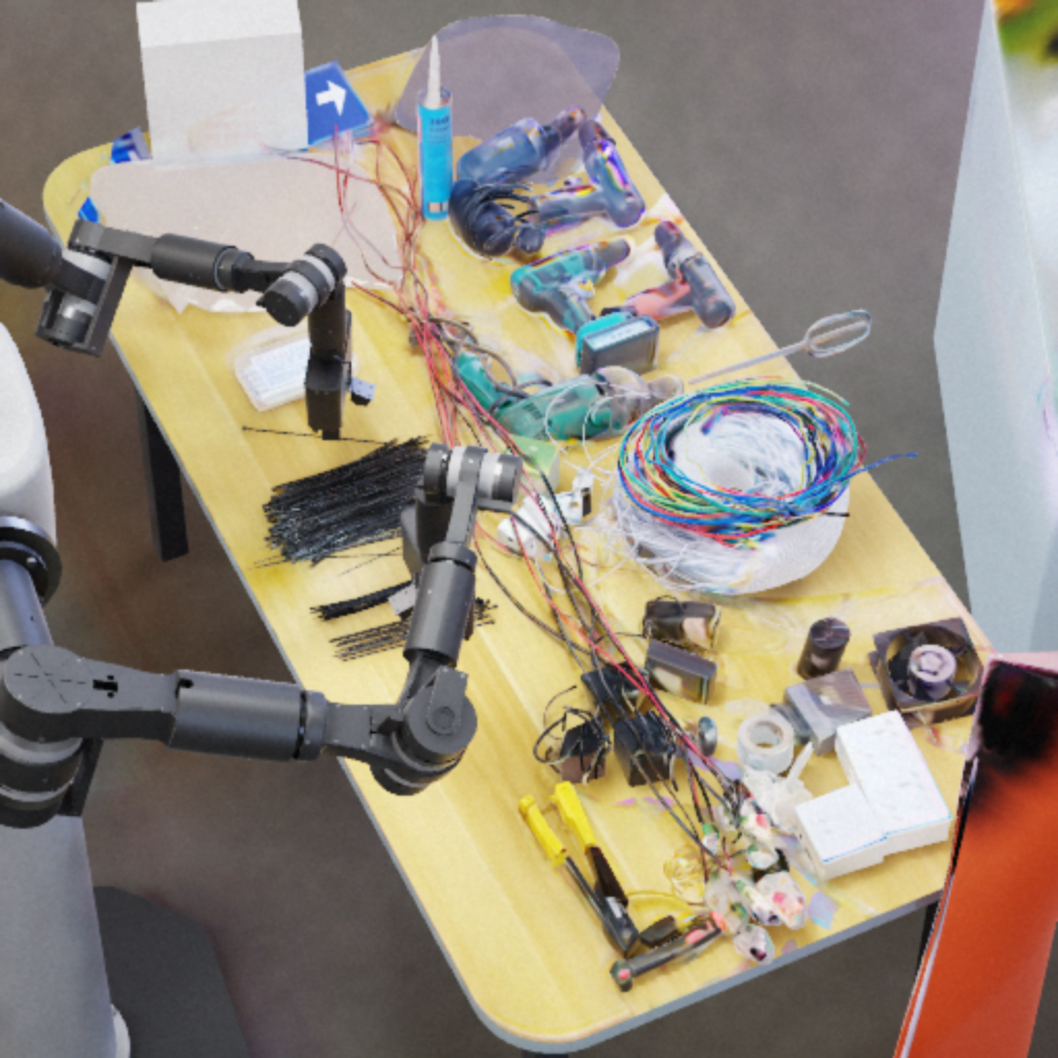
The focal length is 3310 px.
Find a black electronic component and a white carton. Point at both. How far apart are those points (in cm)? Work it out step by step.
Black electronic component: pixel (645, 724), depth ≈ 393.0 cm
White carton: pixel (211, 85), depth ≈ 454.2 cm
Offset across the image ≈ 101.7 cm
Depth offset = 454.2 − 393.0 = 61.2 cm
Distance = √(offset across the image² + depth offset²) = √(101.7² + 61.2²) = 118.7 cm
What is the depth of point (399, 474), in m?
4.27
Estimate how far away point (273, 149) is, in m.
4.65
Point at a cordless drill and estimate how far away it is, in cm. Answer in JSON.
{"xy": [596, 160], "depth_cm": 459.2}
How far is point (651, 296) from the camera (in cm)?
442.6
